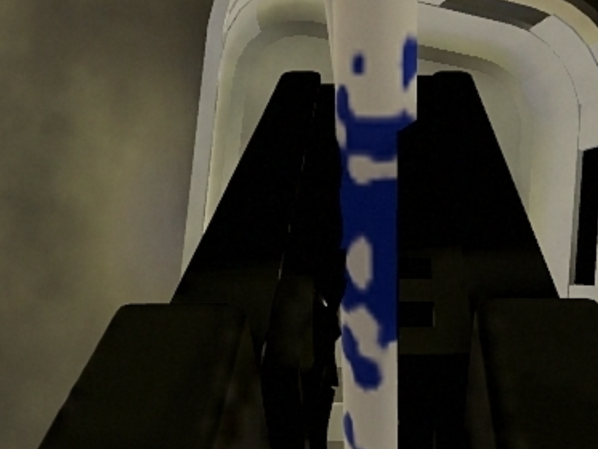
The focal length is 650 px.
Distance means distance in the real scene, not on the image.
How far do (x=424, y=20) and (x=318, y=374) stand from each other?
0.157 metres

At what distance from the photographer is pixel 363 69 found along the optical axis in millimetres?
52

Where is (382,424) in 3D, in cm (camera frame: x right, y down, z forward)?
(0.8, 1.9, 6.1)

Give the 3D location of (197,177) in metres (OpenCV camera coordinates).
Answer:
(-0.019, -0.009, 0.137)

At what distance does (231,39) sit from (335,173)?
12.4 cm

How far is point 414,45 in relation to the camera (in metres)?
0.053

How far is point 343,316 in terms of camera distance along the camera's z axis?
60mm

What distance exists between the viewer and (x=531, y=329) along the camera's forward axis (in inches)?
1.11

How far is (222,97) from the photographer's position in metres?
0.171

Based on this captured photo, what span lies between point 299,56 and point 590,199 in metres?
0.093

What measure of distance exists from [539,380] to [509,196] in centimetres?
2.2

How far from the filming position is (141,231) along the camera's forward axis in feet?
0.579

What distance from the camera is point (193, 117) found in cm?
18.0

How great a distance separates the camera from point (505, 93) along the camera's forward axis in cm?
19.2

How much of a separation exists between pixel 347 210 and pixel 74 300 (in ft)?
0.431

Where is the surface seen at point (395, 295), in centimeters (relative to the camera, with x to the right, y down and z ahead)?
(0.9, 0.6, 5.7)

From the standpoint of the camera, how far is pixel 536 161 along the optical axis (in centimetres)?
19.0
